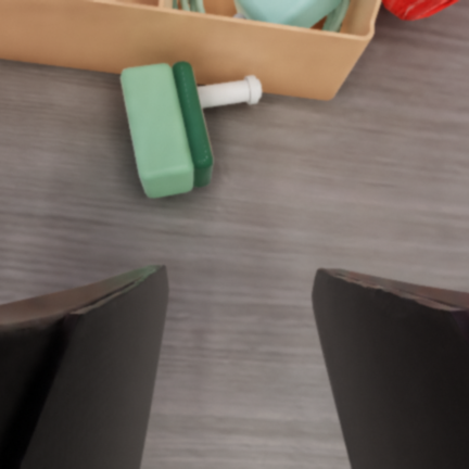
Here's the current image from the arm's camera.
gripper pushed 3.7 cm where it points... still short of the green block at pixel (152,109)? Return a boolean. True
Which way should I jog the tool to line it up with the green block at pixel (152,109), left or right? Left.
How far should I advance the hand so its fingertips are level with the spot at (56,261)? 4.2 cm.
